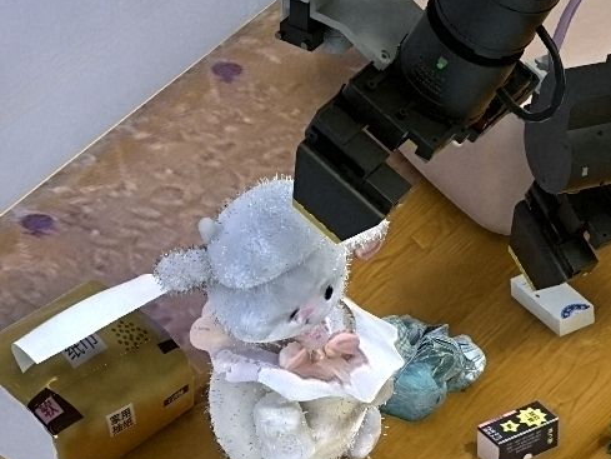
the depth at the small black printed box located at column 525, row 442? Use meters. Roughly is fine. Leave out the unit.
2.4
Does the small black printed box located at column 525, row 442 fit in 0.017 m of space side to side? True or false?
false
